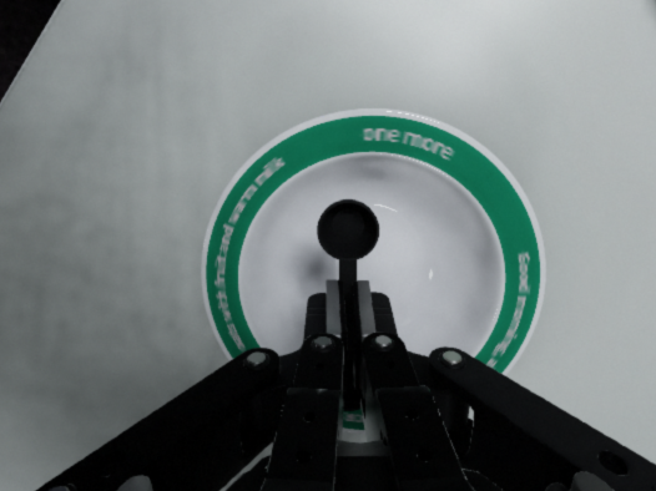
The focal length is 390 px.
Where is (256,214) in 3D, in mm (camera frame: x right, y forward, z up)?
(-34, 184, 15)

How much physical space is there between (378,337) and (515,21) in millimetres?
185

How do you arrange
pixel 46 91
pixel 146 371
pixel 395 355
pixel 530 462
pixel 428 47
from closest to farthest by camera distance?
pixel 530 462 → pixel 395 355 → pixel 428 47 → pixel 46 91 → pixel 146 371

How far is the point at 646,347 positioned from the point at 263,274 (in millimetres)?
237

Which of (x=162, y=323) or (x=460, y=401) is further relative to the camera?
(x=162, y=323)

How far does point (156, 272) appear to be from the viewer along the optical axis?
0.811 ft

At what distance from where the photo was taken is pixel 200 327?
256mm

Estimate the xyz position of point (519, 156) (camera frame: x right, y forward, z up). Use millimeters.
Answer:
(108, 213, 51)

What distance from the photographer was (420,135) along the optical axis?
0.168m

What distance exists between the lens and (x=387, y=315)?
5.35 inches

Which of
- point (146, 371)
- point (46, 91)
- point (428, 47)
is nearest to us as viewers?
point (428, 47)

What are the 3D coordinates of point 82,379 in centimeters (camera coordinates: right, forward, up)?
(-16.7, 27.3, -9.0)

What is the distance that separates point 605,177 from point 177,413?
0.239 meters

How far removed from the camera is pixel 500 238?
0.588 ft

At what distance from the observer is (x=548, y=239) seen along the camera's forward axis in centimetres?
22.5

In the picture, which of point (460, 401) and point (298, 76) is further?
point (298, 76)

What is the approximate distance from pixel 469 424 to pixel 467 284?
106 mm

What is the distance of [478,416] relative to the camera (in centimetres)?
9.6

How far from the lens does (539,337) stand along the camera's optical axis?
0.242 metres

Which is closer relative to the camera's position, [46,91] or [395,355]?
[395,355]

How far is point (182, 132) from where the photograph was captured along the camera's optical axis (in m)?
0.222

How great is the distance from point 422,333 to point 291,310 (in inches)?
2.99

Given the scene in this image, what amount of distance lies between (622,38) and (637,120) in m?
0.044
